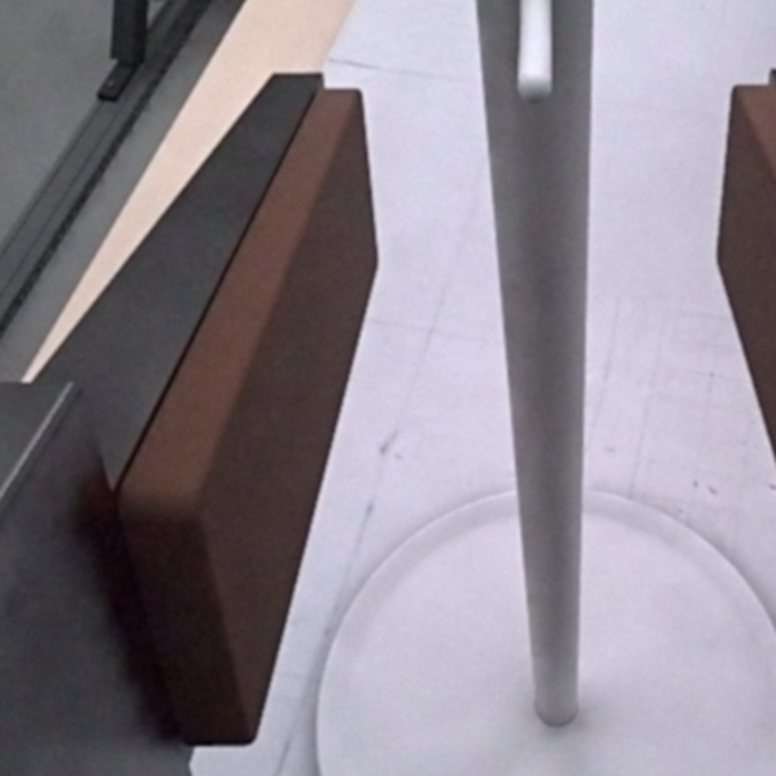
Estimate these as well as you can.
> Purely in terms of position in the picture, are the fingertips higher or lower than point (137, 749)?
The fingertips are higher in the picture.
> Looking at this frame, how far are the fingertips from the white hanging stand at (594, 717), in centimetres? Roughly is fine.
My estimate: 42 centimetres.
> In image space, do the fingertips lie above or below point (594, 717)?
In the picture, the fingertips are above point (594, 717).
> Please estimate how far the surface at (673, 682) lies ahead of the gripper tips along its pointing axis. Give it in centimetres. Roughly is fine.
Around 24 centimetres to go.
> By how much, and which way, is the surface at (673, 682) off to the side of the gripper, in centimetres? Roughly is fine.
Roughly 6 centimetres right.
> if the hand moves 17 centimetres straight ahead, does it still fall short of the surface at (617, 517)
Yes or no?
yes
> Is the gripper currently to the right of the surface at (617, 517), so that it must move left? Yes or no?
no
